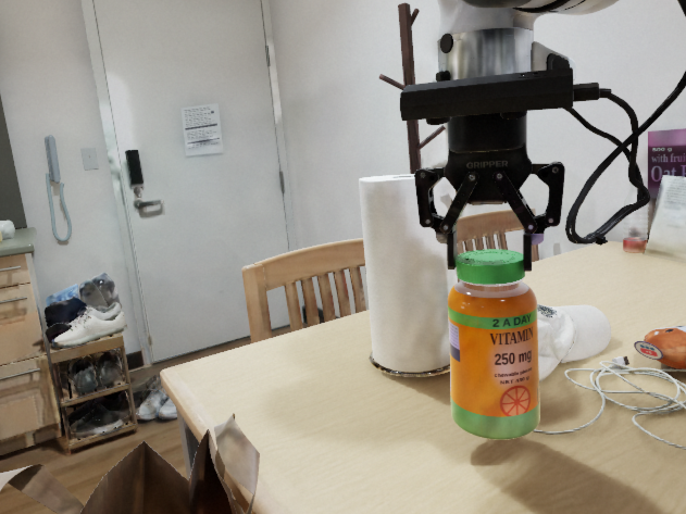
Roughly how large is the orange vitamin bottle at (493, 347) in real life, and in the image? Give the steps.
Physical size ≈ 15.8 cm
Opposite edges: (492, 284), (496, 439)
Apparent size = √((496 − 492)² + (439 − 284)²) = 155 px
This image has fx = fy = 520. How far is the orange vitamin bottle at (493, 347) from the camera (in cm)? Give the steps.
Depth = focal length × physical size ÷ apparent size = 520 × 15.8 ÷ 155 = 53.0 cm
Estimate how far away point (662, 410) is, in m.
0.607
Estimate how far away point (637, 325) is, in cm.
88.5
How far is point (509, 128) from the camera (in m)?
0.463
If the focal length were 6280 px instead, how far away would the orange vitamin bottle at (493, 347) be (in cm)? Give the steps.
Depth = focal length × physical size ÷ apparent size = 6280 × 15.8 ÷ 155 = 640.2 cm
